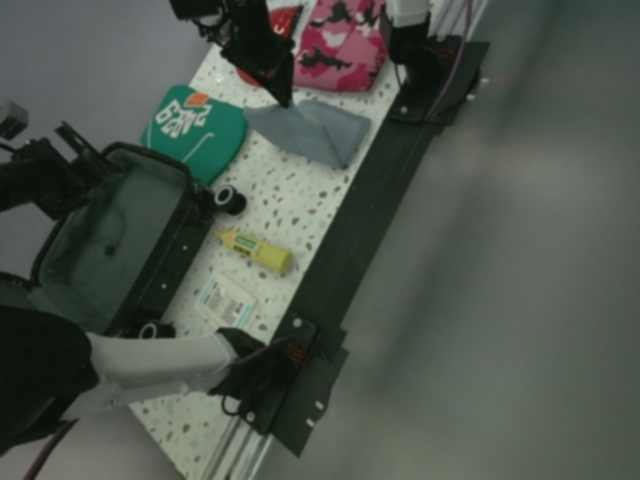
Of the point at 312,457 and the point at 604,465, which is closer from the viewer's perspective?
the point at 604,465

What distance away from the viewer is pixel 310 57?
0.744 meters

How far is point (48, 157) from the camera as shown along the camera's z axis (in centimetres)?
48.9

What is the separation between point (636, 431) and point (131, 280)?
37.37 inches

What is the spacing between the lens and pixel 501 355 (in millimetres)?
428

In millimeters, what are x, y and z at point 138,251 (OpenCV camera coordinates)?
(-463, 29, 836)

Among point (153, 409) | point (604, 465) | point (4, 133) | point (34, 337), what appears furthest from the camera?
point (153, 409)

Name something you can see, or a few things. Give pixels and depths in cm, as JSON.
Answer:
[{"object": "blue grey folded cloth", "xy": [338, 135], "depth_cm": 67.6}, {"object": "yellow bottle", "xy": [244, 247], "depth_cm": 65.9}]

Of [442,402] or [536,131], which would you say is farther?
[536,131]

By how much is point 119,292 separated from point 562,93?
3.310ft

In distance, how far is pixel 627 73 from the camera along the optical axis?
18.57 inches

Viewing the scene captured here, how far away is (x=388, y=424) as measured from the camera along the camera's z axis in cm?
46.2

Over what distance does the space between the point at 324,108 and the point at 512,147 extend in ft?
1.275

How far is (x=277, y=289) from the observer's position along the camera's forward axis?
24.68 inches

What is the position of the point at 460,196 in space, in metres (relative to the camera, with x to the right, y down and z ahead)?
(0.230, -0.072, 0.523)

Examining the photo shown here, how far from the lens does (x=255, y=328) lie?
62.1 centimetres

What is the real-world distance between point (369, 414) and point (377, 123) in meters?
0.528

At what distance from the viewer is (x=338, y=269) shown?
1.905 ft
